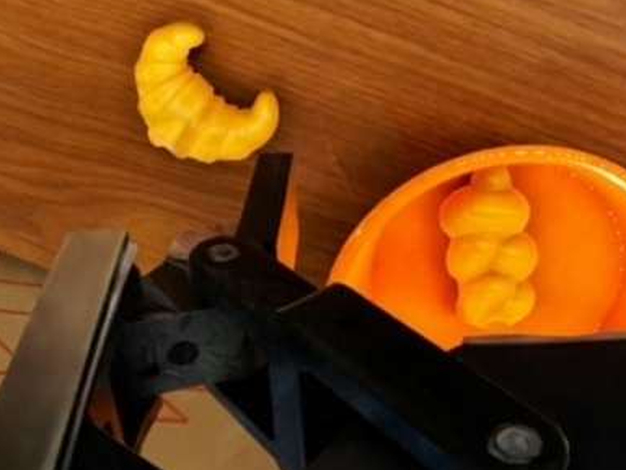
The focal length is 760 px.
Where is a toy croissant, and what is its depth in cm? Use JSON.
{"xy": [191, 129], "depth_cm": 30.4}
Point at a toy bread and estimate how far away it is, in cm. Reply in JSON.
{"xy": [483, 273], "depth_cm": 32.1}
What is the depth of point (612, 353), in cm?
9.6
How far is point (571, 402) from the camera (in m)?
0.09
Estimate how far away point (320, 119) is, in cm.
32.3
